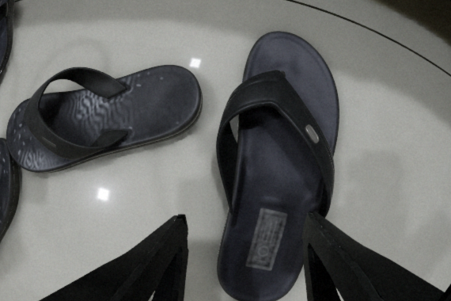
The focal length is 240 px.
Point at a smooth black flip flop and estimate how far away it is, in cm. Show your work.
Position in the image: (289, 77)
Opposite edges: (217, 163), (334, 173)
Span in pixels = sqrt((334 - 217)**2 + (173 - 163)**2) = 117 px
Actual span ~ 10.0 cm
Depth = focal length * actual span / span in pixels = 240 * 10.0 / 117 = 20.5 cm
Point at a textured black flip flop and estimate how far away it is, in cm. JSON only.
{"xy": [83, 121], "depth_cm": 22.0}
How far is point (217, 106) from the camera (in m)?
0.238
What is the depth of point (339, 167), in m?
0.235
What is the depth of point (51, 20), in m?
0.246
